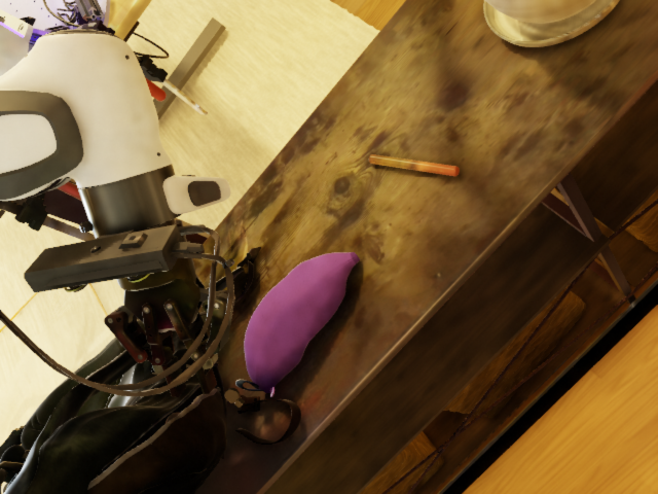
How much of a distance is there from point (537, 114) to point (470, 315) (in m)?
0.393

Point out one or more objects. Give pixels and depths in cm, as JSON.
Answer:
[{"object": "red-orange marker", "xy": [412, 166], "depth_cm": 73.4}, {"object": "purple toy", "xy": [284, 342], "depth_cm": 72.6}]

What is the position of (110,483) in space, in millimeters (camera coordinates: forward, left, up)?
(513, 190, -206)

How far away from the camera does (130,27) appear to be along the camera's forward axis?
38.38 inches

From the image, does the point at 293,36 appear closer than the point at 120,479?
No

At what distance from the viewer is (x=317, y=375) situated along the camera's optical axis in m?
0.734

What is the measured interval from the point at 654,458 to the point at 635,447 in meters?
0.037

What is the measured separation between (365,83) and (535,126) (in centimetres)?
25.8

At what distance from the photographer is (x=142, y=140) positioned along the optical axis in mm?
522

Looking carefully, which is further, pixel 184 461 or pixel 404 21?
pixel 404 21

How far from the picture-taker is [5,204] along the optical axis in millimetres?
1021

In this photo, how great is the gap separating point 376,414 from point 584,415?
531 millimetres

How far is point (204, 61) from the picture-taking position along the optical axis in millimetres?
2288

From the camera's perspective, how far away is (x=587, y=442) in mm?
1237

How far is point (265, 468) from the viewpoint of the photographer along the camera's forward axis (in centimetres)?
73.5

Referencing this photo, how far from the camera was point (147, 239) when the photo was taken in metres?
0.474

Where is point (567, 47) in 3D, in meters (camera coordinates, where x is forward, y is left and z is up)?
(0.681, -0.275, 0.230)

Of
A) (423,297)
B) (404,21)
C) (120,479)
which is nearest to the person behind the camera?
(120,479)
